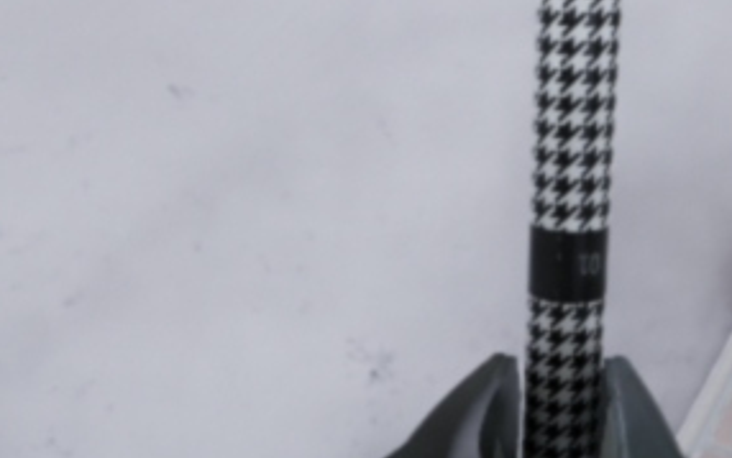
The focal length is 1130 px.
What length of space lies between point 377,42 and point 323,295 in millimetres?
61

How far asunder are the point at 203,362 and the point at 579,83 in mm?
174

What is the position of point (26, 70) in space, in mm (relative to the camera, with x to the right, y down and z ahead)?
(-77, -36, 275)

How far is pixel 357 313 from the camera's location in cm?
27.3

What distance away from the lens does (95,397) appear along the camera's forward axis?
29.5 centimetres

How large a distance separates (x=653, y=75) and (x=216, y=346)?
0.124 meters

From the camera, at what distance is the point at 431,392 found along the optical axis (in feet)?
0.901

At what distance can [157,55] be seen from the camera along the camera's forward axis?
0.267m

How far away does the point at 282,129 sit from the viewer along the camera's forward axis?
26.5 cm

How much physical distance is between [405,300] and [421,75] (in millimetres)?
53

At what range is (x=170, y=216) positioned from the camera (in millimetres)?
277

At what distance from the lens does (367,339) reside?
0.275 meters

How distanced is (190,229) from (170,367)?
0.037 metres

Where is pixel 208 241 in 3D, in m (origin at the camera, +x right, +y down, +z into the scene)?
(-0.037, 0.003, 0.277)

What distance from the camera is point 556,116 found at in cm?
13.4

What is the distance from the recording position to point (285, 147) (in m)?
0.266

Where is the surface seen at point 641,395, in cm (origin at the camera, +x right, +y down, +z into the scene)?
(3.1, 1.9, 12.5)
